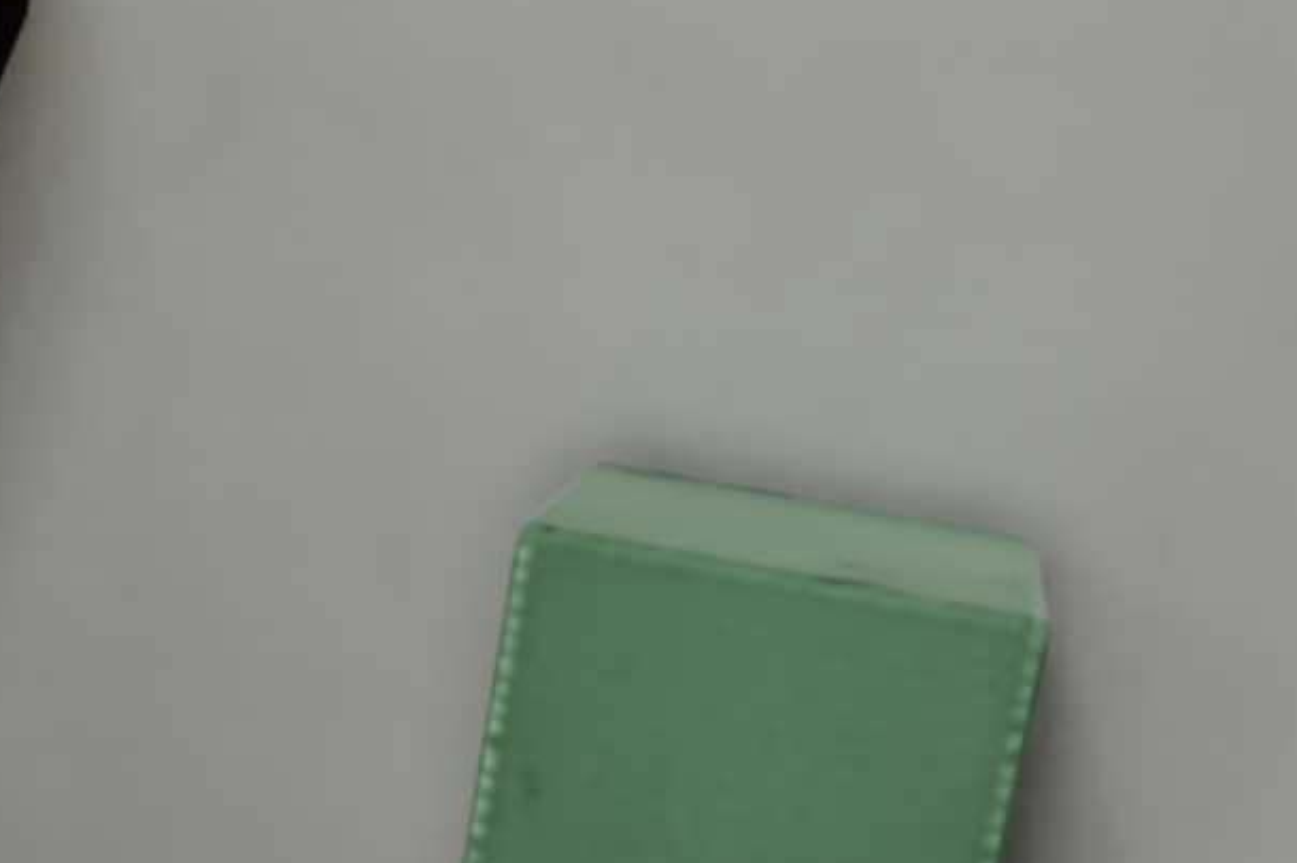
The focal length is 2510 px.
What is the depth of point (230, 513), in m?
0.282
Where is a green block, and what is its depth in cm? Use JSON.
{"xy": [834, 817], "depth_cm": 22.3}
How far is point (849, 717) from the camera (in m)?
0.221
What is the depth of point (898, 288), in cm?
25.9
